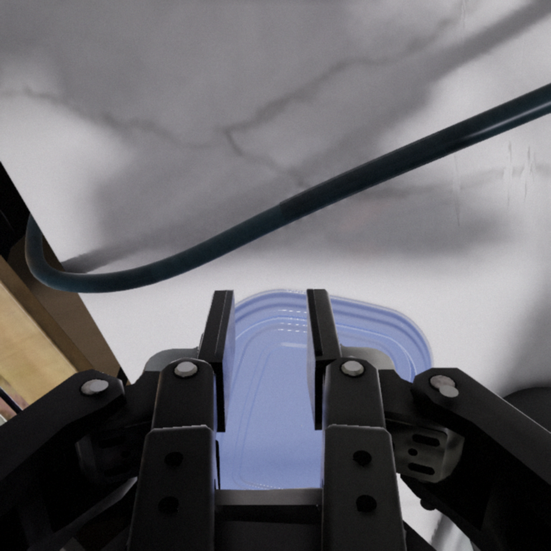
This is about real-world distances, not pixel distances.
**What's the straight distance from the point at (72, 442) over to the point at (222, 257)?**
0.147 m

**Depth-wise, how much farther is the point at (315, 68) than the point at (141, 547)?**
0.130 m

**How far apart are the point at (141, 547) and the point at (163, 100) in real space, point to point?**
0.176 m

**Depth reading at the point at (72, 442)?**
0.101 m

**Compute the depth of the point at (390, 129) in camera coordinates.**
0.213 m

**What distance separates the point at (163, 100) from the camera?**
0.209 m

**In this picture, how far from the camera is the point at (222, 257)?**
0.241 m

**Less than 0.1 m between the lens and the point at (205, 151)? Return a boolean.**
false

